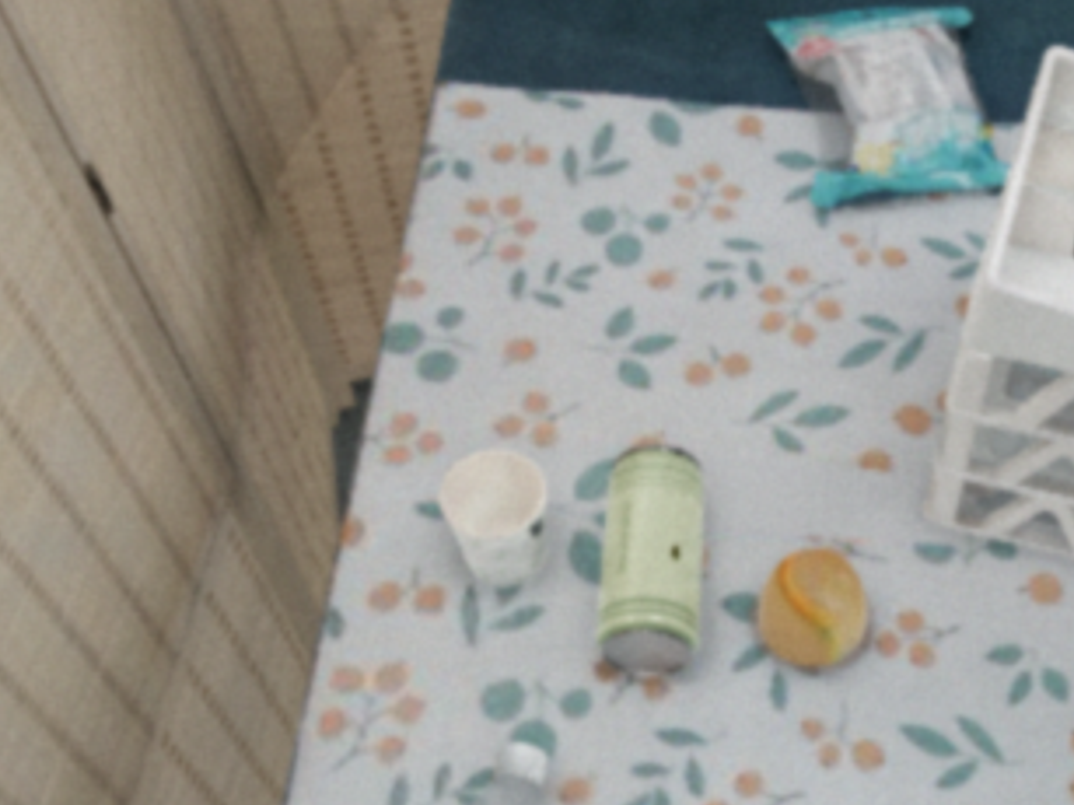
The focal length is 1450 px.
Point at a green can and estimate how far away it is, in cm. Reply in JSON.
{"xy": [659, 484], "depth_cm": 95.9}
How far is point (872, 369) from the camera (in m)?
1.097
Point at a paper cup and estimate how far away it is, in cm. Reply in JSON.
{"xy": [509, 547], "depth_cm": 94.5}
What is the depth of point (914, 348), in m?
1.109
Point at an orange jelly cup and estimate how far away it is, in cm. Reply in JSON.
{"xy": [795, 624], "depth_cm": 93.1}
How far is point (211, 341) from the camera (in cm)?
133.0
